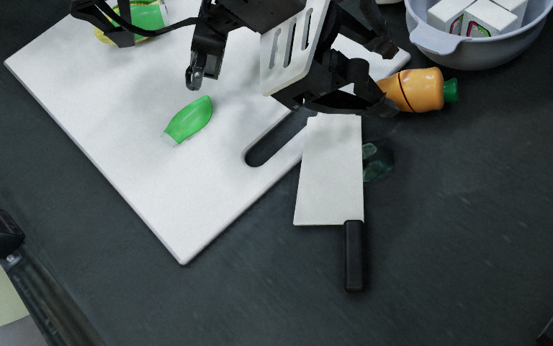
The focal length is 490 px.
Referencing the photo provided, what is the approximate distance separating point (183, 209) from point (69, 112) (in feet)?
0.60

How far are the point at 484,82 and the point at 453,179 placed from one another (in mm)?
102

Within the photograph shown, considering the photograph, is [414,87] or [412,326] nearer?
[412,326]

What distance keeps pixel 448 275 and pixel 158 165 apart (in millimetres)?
263

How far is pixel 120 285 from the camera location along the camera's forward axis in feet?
1.33

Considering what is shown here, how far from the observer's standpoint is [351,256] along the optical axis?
365 mm

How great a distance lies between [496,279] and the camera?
34.7 cm

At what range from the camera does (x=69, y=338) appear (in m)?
0.39

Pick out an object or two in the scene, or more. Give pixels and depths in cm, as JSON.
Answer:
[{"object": "toy cleaver", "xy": [327, 136], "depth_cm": 42.7}, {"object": "green husk", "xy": [196, 117], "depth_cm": 45.9}]

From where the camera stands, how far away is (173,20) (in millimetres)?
548

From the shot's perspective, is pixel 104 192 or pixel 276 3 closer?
pixel 276 3

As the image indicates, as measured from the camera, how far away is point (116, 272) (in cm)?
41.2

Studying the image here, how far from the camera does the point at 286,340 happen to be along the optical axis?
35.6 cm

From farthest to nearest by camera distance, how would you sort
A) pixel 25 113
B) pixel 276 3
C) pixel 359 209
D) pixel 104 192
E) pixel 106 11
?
pixel 25 113 → pixel 104 192 → pixel 359 209 → pixel 276 3 → pixel 106 11

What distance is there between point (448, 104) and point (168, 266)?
27.4 centimetres

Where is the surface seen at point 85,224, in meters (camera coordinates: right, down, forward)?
(-0.171, 0.046, 0.443)

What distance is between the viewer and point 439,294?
1.148ft

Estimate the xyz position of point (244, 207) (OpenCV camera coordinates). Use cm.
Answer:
(-2.7, 2.9, 41.2)
